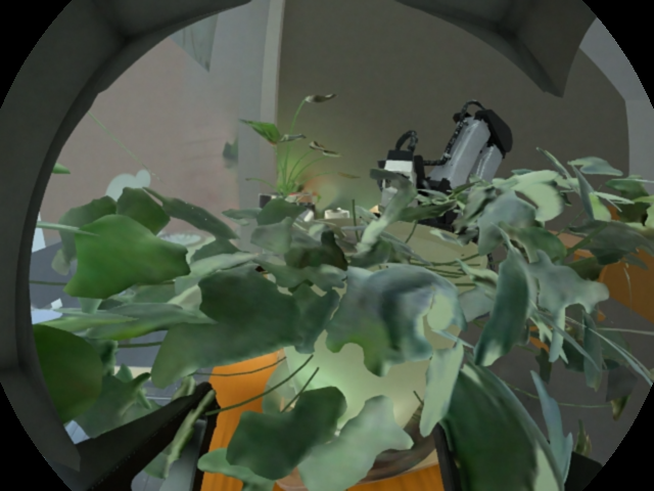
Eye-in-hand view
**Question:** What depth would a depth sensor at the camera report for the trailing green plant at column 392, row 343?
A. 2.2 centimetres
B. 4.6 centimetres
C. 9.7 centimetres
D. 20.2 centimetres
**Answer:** B

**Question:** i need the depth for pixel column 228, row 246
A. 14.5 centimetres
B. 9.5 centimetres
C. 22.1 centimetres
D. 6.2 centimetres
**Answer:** B

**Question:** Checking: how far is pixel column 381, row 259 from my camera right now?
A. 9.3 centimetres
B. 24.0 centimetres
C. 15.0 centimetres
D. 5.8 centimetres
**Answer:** A

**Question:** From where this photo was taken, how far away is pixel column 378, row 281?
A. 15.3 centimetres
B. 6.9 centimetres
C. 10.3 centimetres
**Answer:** B

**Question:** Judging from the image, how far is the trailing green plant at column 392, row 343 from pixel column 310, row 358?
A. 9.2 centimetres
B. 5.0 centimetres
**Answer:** A

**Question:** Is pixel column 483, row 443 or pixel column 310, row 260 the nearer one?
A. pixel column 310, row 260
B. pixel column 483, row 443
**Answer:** B

